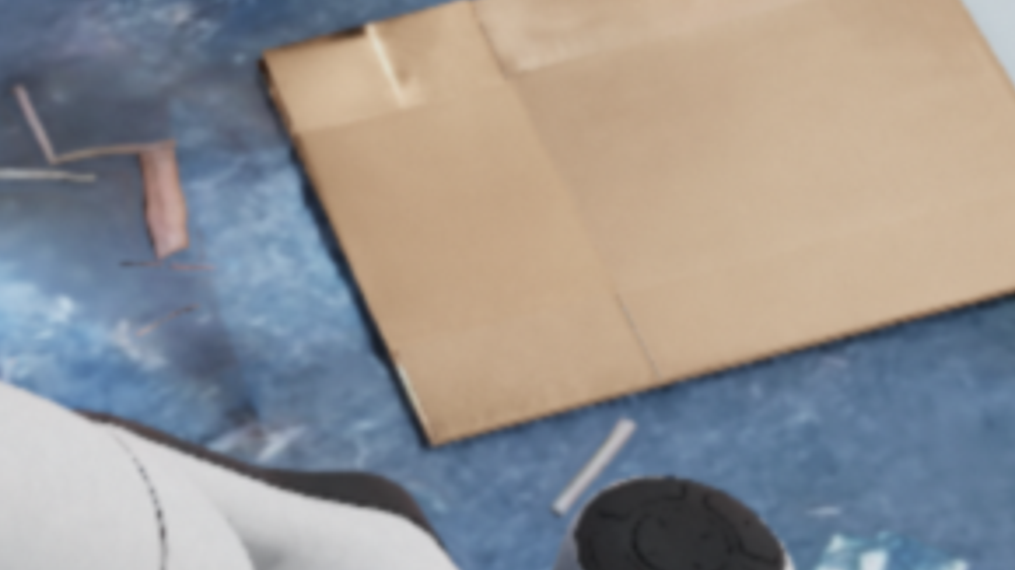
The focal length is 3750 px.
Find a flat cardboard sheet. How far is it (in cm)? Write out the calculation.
Location: (838, 110)
Edge pixels: (340, 250), (1007, 73)
Size in pixels = √((1007 − 340)² + (250 − 73)²) = 690 px
Actual size ≈ 37.0 cm
Depth = focal length × actual size / size in pixels = 3750 × 37.0 / 690 = 201.1 cm
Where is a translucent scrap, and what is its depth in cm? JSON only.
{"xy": [894, 568], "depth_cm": 180.7}
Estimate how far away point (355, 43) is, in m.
2.022
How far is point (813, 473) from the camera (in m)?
1.849
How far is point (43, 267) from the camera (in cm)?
195.7
